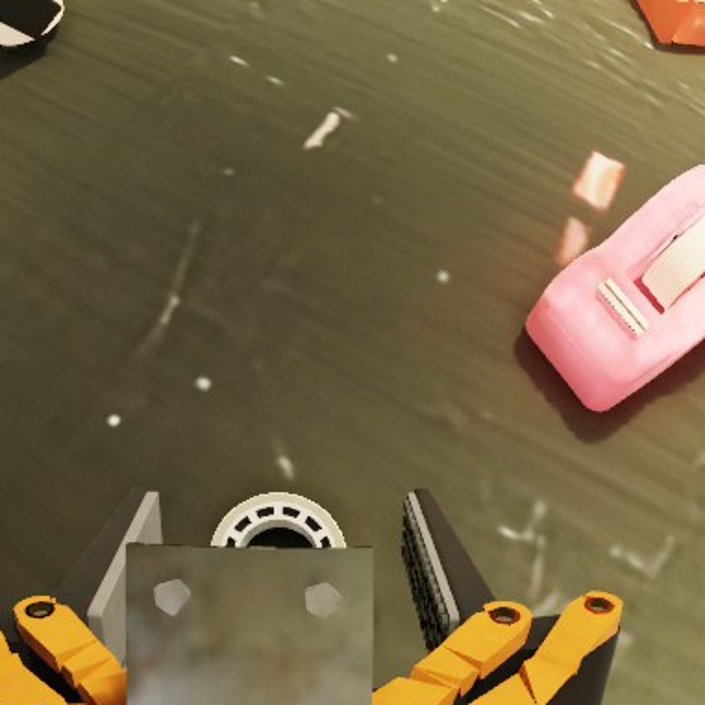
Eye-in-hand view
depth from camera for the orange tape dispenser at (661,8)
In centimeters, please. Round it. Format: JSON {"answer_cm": 33}
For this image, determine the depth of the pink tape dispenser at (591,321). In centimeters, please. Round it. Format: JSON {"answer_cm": 24}
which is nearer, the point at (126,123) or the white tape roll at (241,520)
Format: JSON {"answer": "white tape roll at (241,520)"}
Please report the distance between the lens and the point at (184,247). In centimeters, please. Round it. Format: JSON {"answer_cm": 27}
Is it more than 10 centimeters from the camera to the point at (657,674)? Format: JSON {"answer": true}
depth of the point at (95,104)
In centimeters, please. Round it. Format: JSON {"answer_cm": 30}
